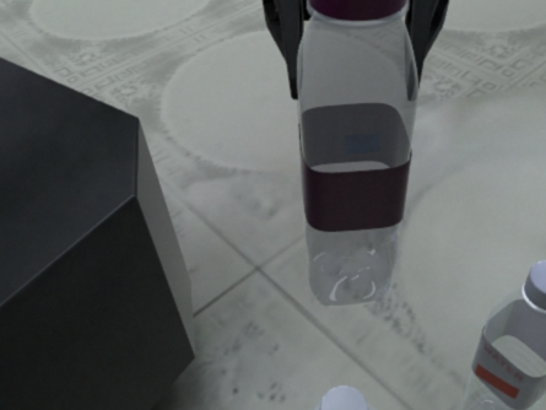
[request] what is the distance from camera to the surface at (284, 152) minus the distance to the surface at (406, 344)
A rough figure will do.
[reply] About 0.22 m
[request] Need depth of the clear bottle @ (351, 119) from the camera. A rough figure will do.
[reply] About 0.22 m
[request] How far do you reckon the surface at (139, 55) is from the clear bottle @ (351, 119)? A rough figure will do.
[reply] About 0.84 m
